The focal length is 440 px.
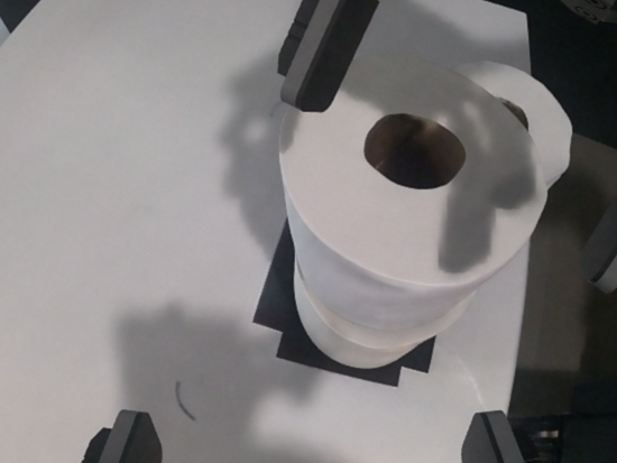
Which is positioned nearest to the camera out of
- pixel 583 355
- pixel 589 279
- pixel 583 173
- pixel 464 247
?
pixel 589 279

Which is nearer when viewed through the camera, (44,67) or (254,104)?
(254,104)

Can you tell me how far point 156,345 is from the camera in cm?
35.7

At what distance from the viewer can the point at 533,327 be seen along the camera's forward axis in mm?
1083

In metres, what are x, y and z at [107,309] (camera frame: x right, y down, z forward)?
(-0.185, 0.073, 0.370)

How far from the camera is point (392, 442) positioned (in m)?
0.322

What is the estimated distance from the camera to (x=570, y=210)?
1229mm

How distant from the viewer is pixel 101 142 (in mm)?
447

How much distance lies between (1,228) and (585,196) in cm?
151.6

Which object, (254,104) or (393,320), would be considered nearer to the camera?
(393,320)

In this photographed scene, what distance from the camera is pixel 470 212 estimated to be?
178mm

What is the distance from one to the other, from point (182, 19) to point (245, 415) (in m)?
0.494

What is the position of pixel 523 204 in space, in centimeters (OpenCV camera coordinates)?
(9.5, -1.2, 17.9)

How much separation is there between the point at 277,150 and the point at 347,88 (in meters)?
0.236

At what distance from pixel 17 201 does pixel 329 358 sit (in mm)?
378

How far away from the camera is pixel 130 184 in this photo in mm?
424

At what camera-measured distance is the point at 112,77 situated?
489mm

